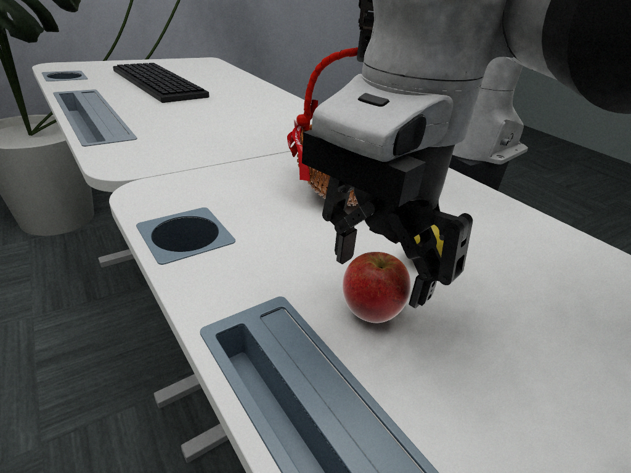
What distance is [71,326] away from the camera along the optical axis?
51.62 inches

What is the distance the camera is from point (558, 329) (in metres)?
0.431

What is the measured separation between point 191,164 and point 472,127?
1.856 feet

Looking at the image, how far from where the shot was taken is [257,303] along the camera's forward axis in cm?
42.4

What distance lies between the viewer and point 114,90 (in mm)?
1024

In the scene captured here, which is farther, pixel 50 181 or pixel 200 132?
pixel 50 181

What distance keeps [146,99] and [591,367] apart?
1.037m

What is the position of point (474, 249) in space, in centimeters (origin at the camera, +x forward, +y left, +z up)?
(54.9, -22.3, -1.8)

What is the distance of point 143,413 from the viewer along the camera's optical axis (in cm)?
108.5

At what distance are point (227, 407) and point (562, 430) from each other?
283 mm

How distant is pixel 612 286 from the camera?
505 millimetres

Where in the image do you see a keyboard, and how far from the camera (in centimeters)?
(146, 77), 107.6 centimeters

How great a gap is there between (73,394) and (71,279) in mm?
535

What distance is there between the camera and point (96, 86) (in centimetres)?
104.2

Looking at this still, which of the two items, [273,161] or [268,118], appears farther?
[268,118]

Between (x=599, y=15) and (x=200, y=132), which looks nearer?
(x=599, y=15)

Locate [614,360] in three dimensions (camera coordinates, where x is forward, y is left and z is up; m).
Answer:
(0.400, -0.306, -0.127)

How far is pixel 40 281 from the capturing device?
147.3 centimetres

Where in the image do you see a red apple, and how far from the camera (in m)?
[371, 297], 0.373 m
